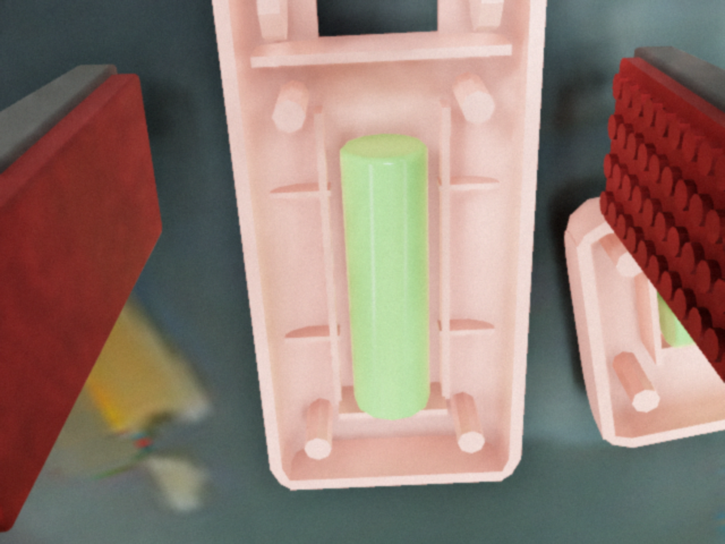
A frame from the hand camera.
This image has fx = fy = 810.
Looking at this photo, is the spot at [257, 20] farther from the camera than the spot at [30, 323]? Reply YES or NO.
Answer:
YES
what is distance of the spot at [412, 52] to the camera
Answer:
11.7 centimeters
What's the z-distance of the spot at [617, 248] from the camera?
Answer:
13.2 centimeters
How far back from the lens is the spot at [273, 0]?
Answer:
10.7 centimeters
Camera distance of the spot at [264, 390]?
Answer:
14.0 centimeters
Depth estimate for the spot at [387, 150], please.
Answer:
12.5 centimeters
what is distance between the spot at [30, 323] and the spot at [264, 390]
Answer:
7.8 centimeters
